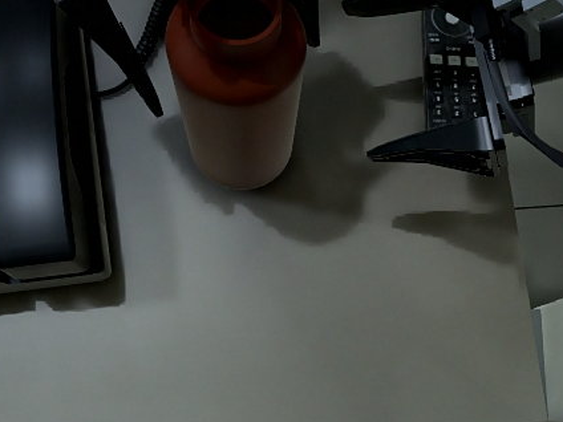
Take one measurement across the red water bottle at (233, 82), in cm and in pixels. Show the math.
Real size ≈ 7.2 cm
Endpoints: (178, 97), (303, 65)
Size in pixels = √((303 - 178)² + (97 - 65)²) = 129 px
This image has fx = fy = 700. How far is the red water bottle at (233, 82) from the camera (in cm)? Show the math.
Depth = focal length × real size / size in pixels = 700 × 7.2 / 129 = 39.1 cm
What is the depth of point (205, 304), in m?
0.479
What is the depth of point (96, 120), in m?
0.498
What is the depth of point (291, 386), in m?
0.475
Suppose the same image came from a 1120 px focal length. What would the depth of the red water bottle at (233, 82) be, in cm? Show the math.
Depth = focal length × real size / size in pixels = 1120 × 7.2 / 129 = 62.5 cm
